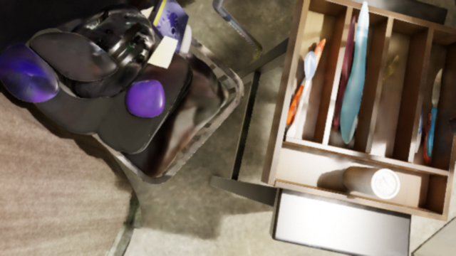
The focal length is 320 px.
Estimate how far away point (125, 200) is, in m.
1.095
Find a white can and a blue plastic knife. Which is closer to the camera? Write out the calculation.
White can: pixel (368, 177), depth ≈ 44.3 cm
Blue plastic knife: pixel (353, 89), depth ≈ 50.6 cm
Comparison: 44.3 < 50.6
Answer: white can
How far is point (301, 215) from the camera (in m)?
0.507
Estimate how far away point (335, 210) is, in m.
0.516
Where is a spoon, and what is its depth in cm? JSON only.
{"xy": [312, 65], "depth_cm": 50.5}
